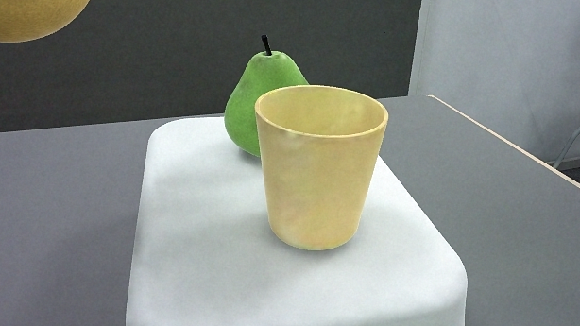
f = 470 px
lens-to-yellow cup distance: 23.5 cm
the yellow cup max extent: 10.0 cm
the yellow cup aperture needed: 6.2 cm
